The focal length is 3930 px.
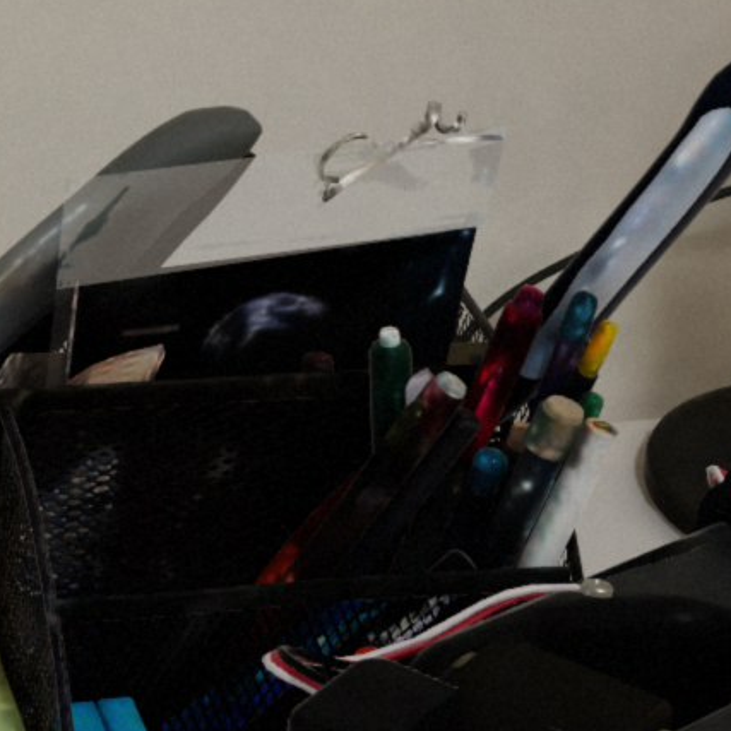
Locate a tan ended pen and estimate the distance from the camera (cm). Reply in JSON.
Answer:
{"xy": [524, 502], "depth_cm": 92.2}

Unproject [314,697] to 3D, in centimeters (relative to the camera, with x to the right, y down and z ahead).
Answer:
(-0.8, 4.9, 57.9)

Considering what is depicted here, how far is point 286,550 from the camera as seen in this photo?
95.5 cm

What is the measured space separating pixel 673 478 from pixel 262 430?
0.773 ft

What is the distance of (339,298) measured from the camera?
3.101ft

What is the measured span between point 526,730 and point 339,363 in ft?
1.250

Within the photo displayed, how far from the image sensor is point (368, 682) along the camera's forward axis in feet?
1.912

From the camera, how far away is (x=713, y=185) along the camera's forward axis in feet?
3.035

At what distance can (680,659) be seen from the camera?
64.2cm

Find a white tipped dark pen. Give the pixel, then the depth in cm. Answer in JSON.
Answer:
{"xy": [439, 403], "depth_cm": 92.1}

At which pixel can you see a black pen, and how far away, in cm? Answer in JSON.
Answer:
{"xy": [396, 514], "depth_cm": 93.6}

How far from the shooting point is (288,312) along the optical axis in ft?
3.092

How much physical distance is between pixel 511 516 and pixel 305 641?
0.200 feet

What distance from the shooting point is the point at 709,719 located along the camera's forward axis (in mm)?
594

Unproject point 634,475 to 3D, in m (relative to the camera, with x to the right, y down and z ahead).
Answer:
(0.080, 0.033, 1.171)

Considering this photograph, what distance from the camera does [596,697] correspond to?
1.943 ft
